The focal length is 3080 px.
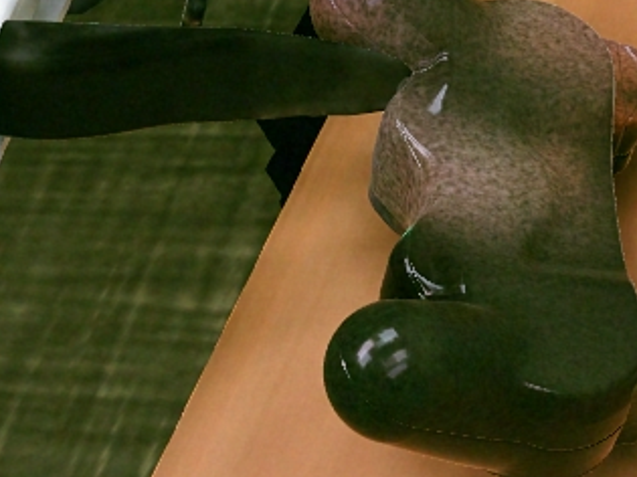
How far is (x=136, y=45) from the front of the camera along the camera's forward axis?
78.6 centimetres

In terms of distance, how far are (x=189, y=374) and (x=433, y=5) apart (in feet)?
2.30

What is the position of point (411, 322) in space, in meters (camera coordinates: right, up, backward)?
(0.021, -0.019, -0.710)

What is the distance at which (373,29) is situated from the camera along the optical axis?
0.79 meters

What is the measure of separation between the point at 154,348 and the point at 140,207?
0.09 m

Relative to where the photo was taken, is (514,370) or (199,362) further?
(199,362)

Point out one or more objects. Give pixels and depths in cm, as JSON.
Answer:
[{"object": "black gamepad", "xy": [514, 269], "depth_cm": 74.4}]

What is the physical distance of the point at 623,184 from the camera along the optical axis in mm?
811

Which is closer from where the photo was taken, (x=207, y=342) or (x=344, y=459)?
(x=344, y=459)

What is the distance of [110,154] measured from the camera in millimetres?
1587

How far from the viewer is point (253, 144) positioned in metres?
1.55

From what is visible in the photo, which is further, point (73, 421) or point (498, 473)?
point (73, 421)

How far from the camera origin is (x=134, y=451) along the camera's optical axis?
1.46 m

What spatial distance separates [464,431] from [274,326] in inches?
4.79

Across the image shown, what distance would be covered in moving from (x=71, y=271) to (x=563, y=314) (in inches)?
32.63

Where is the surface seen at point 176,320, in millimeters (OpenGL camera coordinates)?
(-69, -40, -1498)

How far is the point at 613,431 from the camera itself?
2.425 ft

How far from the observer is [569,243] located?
75.9 cm
